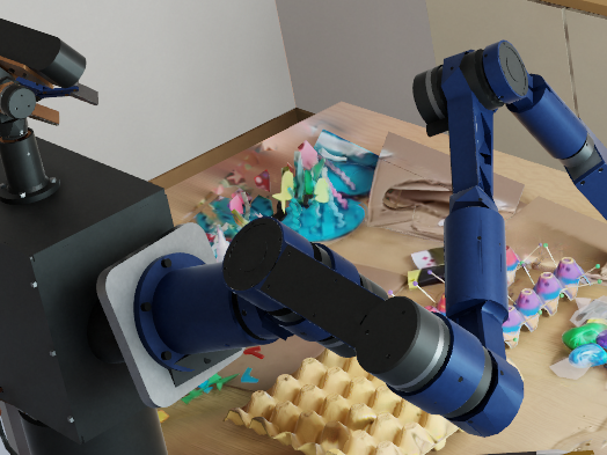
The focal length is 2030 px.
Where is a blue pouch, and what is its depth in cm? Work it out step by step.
Location: (586, 358)
Edge pixels: (556, 374), (602, 349)
Size in pixels = √((602 − 556)² + (374 − 349)²) = 52 px
Physical size ≈ 7.3 cm
Depth = focal length × physical size / size in pixels = 2030 × 7.3 / 52 = 285.0 cm
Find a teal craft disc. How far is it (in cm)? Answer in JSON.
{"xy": [342, 219], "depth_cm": 331.5}
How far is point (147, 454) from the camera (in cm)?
241.8
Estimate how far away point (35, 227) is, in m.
2.217
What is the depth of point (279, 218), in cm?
335.1
